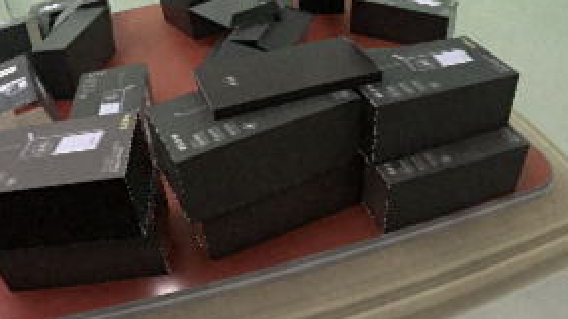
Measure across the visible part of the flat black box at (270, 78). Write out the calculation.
Actual size ≈ 16.6 cm
Opposite edges: (202, 95), (369, 55)
Size in the image = sqrt((369 - 202)^2 + (95 - 55)^2) = 172 px
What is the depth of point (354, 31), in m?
0.875
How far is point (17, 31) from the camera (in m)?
0.721
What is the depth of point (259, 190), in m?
0.446
